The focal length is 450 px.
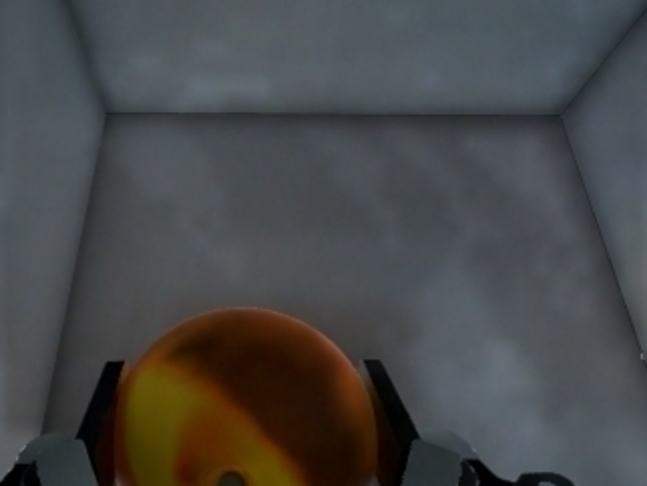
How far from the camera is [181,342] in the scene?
111 mm

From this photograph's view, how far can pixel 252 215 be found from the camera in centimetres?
21.3

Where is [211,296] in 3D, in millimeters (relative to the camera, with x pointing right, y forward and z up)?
(-51, 188, -24)

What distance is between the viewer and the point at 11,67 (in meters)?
0.138

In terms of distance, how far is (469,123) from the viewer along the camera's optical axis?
0.866 ft

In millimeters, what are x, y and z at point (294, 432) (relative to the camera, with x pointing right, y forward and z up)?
(-8, 100, -45)

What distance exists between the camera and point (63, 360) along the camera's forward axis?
16.2 cm

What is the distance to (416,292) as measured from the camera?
0.206m

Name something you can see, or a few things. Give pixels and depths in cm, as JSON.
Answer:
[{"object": "orange toy food", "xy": [232, 482], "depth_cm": 9.6}]

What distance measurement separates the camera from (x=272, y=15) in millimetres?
205

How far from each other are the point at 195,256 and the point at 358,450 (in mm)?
119

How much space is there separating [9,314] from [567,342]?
0.701 feet

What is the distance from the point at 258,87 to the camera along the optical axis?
0.234 meters

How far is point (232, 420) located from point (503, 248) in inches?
6.47

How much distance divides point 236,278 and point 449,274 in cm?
9.3
